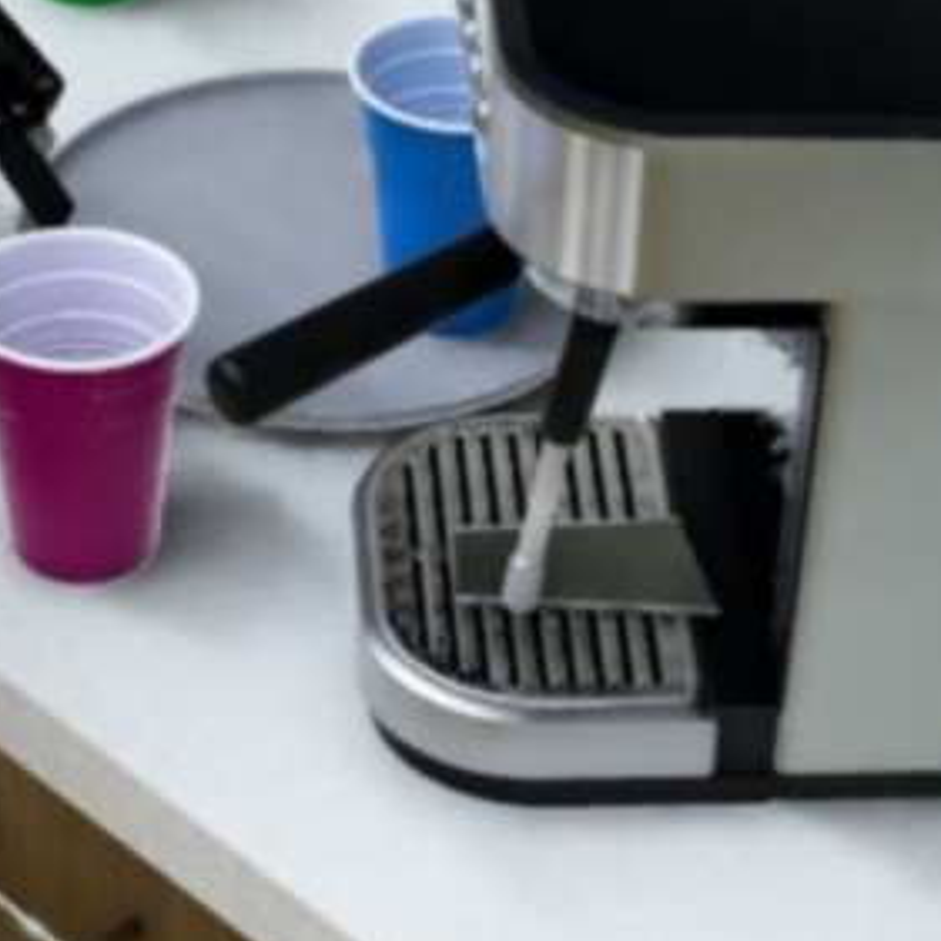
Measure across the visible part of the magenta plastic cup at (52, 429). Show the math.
Actual span ≈ 13.3 cm
Edges: (27, 568), (89, 228)
Span in pixels = √((89 − 27)² + (568 − 228)²) = 346 px
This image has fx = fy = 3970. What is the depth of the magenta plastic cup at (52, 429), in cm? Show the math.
Depth = focal length × actual span ÷ span in pixels = 3970 × 13.3 ÷ 346 = 152.6 cm
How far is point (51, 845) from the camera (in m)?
1.590
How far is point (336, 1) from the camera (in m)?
1.881
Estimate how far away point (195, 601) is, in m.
1.535
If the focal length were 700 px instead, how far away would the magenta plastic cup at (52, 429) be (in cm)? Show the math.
Depth = focal length × actual span ÷ span in pixels = 700 × 13.3 ÷ 346 = 26.9 cm
